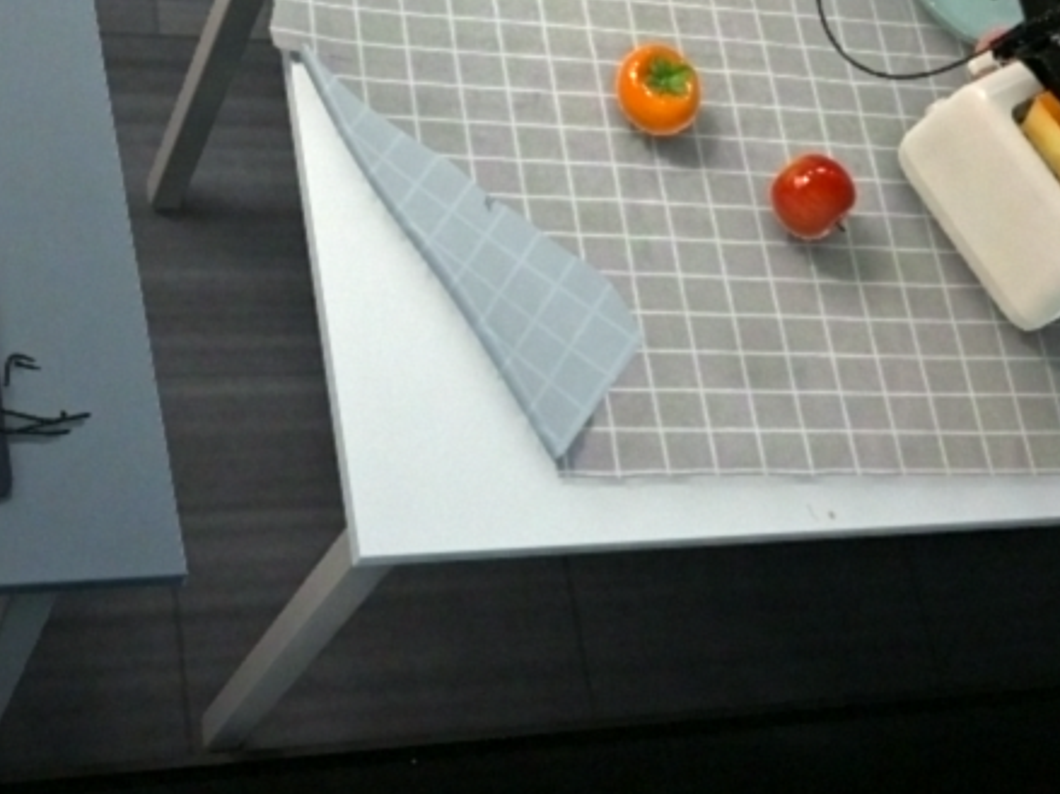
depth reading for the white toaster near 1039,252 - 1.88 m.
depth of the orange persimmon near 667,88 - 1.90 m.
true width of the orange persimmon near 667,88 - 0.09 m.
